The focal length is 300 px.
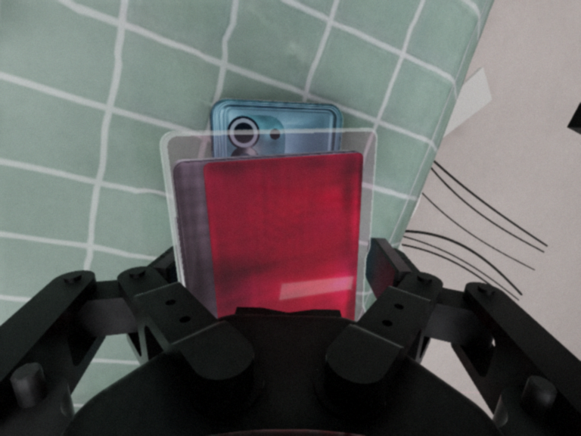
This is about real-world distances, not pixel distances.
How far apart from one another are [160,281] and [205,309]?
0.030 meters

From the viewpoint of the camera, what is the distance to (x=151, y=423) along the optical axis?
5.4 centimetres

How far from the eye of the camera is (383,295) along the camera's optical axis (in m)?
0.085

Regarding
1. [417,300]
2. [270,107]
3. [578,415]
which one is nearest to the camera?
[578,415]

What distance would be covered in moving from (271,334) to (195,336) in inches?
0.84

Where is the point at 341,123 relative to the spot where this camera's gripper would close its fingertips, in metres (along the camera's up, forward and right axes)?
(0.071, 0.018, 0.031)

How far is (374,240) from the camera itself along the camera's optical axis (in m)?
0.141

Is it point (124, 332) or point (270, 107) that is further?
point (270, 107)

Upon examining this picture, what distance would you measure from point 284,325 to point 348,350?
0.94 inches

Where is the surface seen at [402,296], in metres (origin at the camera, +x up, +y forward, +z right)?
(-0.022, 0.085, 0.032)

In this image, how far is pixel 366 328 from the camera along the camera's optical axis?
72mm

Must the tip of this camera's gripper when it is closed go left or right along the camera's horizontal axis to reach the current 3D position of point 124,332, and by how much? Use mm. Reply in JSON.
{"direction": "left", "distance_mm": 55}

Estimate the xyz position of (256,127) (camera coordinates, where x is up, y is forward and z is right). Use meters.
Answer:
(0.048, 0.160, -0.018)

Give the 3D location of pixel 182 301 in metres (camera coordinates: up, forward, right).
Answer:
(-0.022, 0.079, -0.029)

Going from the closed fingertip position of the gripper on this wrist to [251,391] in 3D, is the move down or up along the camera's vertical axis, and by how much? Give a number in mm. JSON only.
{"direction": "down", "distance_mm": 19}

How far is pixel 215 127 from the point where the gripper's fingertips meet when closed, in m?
0.074

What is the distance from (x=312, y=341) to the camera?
0.247 feet

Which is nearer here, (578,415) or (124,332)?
(578,415)

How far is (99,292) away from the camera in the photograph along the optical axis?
0.099 m

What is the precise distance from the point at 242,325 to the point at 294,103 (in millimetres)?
125

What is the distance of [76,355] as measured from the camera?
9.2 centimetres

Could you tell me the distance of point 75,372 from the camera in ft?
0.282

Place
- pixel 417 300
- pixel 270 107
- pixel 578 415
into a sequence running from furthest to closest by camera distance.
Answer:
1. pixel 270 107
2. pixel 417 300
3. pixel 578 415

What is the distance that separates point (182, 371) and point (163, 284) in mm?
41

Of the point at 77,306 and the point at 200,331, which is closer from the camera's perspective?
the point at 200,331

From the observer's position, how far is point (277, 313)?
0.087 metres
